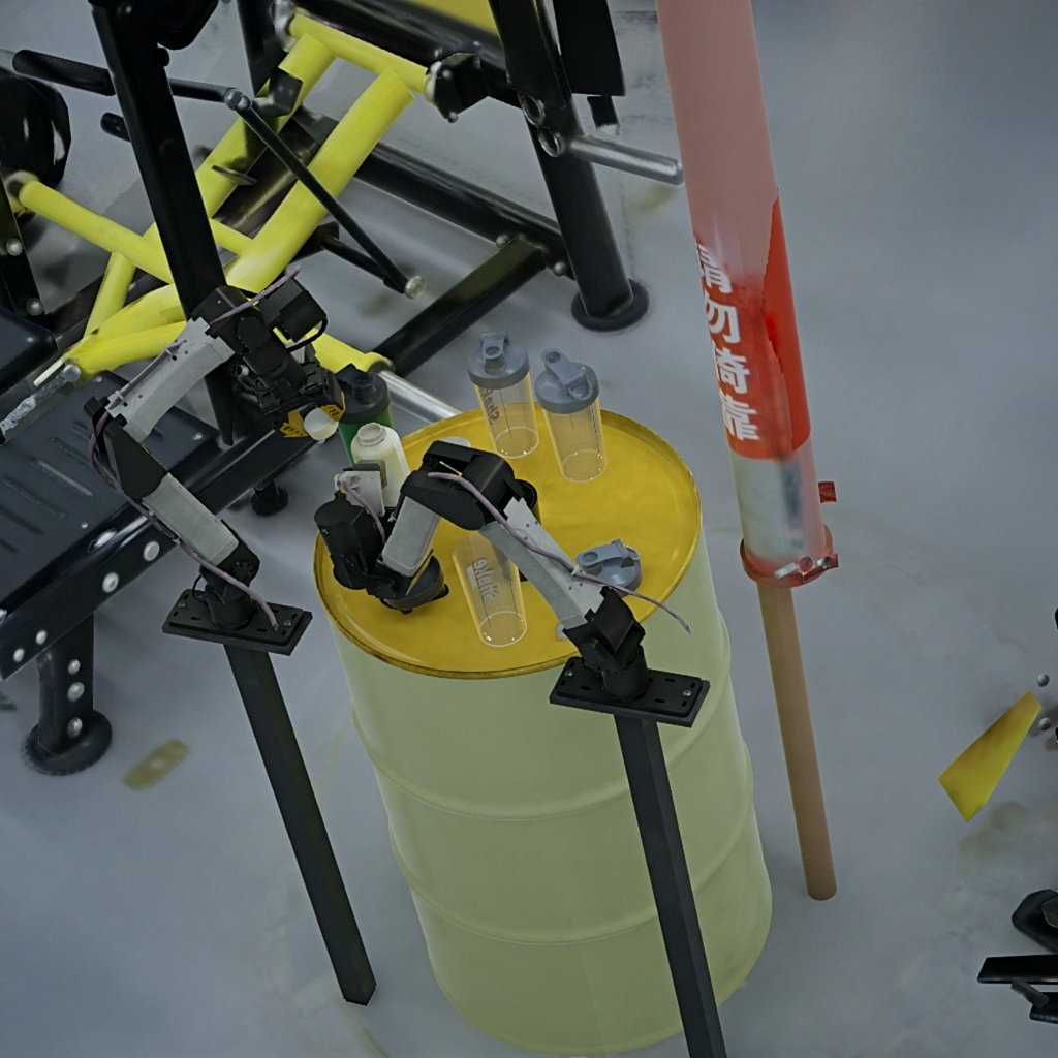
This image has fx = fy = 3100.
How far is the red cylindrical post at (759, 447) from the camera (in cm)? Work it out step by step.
Actual size ≈ 11.9 cm
Edges: (729, 452), (811, 439)
Size in pixels = √((811 - 729)² + (452 - 439)²) = 83 px
Depth = focal length · actual size / size in pixels = 3100 · 11.9 / 83 = 444.5 cm
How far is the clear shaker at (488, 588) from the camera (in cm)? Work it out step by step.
Actual size ≈ 7.9 cm
Edges: (466, 596), (519, 579)
Size in pixels = √((519 - 466)² + (596 - 579)²) = 56 px
Depth = focal length · actual size / size in pixels = 3100 · 7.9 / 56 = 437.3 cm
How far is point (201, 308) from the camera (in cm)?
420.7
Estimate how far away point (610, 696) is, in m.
4.25
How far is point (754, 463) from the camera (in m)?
4.39
